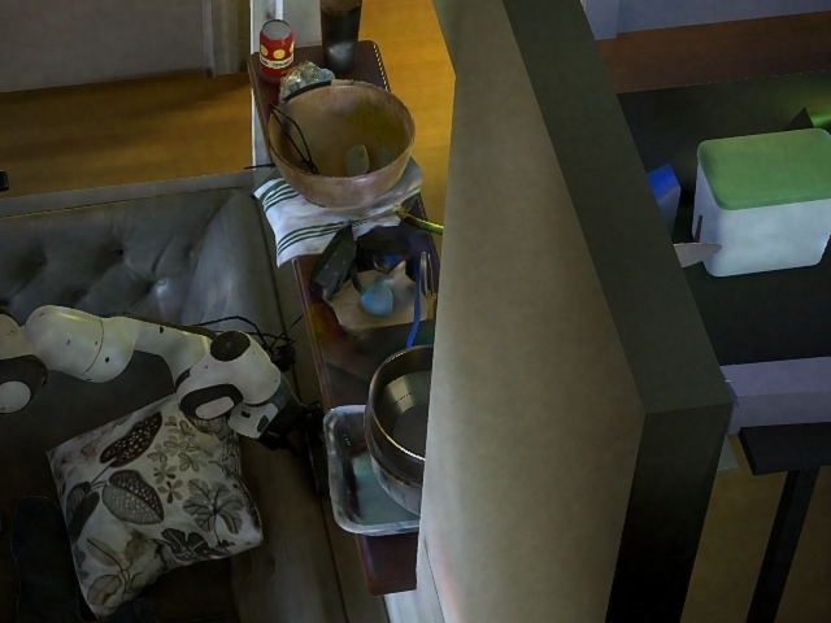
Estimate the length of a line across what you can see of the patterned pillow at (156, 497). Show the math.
Real span: about 35.3 cm
Edges: (68, 537), (240, 461)
Span in the image = sqrt((240 - 68)^2 + (537 - 461)^2) = 188 px
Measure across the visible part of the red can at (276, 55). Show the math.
Real span: about 12.7 cm
Edges: (276, 19), (276, 84)
Span in the image = 84 - 19 = 65 px
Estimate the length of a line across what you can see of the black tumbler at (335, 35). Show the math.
Real span: about 7.2 cm
Edges: (321, 35), (358, 35)
Span in the image = 358 - 321 = 37 px
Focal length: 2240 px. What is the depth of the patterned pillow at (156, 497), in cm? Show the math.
Depth = focal length * real span / span in the image = 2240 * 35.3 / 188 = 420.6 cm
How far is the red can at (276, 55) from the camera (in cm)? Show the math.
Depth = focal length * real span / span in the image = 2240 * 12.7 / 65 = 437.7 cm
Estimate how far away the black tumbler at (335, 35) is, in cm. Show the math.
Depth = focal length * real span / span in the image = 2240 * 7.2 / 37 = 435.9 cm
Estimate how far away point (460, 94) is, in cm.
280.0
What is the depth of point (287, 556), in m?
4.075
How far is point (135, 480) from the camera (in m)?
4.187
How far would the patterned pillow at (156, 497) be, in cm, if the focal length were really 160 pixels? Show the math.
Depth = focal length * real span / span in the image = 160 * 35.3 / 188 = 30.0 cm
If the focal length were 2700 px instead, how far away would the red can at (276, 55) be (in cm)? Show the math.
Depth = focal length * real span / span in the image = 2700 * 12.7 / 65 = 527.5 cm
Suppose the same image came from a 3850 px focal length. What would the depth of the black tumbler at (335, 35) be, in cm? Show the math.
Depth = focal length * real span / span in the image = 3850 * 7.2 / 37 = 749.2 cm
